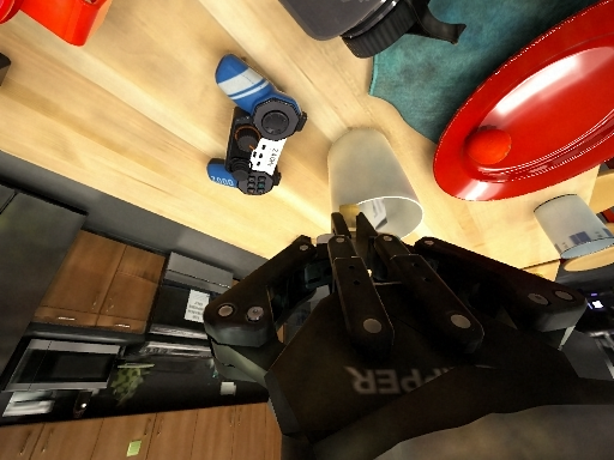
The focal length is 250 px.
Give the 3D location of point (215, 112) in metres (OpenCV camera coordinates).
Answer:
(-0.101, -0.130, 0.272)

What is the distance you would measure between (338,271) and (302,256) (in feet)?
0.073

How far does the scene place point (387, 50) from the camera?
230 mm

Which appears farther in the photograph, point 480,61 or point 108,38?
point 480,61

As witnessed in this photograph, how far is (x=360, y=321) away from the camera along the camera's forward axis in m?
0.069

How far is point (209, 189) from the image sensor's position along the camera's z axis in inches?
14.73

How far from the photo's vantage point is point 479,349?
68mm

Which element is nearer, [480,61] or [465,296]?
[465,296]

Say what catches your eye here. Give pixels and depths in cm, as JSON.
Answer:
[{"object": "small red ball", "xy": [479, 150], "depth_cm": 29.3}, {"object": "cup", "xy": [564, 218], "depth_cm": 42.6}]

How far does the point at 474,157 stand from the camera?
30.4cm

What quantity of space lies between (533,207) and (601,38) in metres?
0.324

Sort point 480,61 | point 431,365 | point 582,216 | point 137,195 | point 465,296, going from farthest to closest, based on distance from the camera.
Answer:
point 582,216
point 137,195
point 480,61
point 465,296
point 431,365

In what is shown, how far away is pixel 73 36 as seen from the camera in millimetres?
153

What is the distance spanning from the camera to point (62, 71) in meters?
0.230

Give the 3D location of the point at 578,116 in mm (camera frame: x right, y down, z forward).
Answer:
(323, -135, 295)

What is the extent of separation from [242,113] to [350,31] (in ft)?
0.394

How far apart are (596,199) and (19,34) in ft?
5.314

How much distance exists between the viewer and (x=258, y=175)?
11.90 inches
